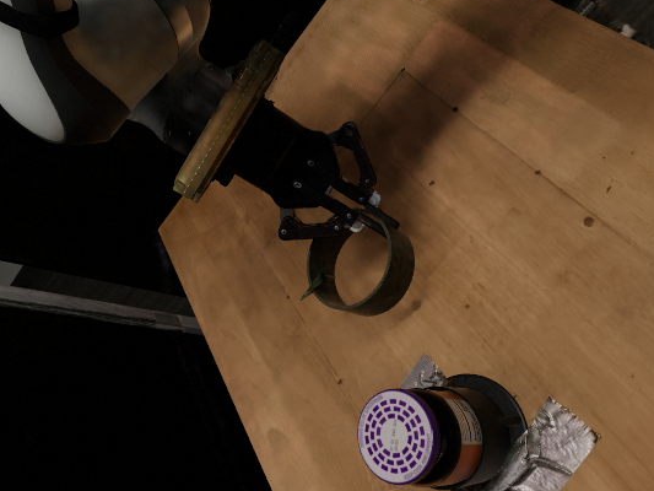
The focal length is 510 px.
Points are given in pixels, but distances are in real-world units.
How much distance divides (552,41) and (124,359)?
820 millimetres

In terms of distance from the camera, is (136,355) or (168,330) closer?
(136,355)

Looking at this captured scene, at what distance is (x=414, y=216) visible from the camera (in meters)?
0.57

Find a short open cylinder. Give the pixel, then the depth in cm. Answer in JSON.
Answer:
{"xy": [392, 291], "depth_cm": 48.5}

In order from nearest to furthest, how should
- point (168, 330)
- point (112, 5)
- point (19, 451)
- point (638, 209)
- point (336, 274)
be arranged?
point (112, 5), point (638, 209), point (336, 274), point (19, 451), point (168, 330)

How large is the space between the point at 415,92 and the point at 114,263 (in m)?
0.63

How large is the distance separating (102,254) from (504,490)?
746 mm

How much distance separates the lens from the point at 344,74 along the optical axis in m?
0.69

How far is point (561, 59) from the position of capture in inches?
19.91

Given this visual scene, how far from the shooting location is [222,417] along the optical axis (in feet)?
3.13

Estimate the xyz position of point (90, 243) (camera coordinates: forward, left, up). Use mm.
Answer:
(874, 401, 3)

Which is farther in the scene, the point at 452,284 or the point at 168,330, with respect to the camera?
the point at 168,330

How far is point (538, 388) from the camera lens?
0.45m

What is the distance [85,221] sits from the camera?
0.84 metres

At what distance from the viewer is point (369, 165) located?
1.569 ft

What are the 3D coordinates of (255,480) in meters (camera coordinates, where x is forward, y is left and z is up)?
(0.886, 0.121, -0.401)

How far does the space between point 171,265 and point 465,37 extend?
2.206ft

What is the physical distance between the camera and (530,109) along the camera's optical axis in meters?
0.51
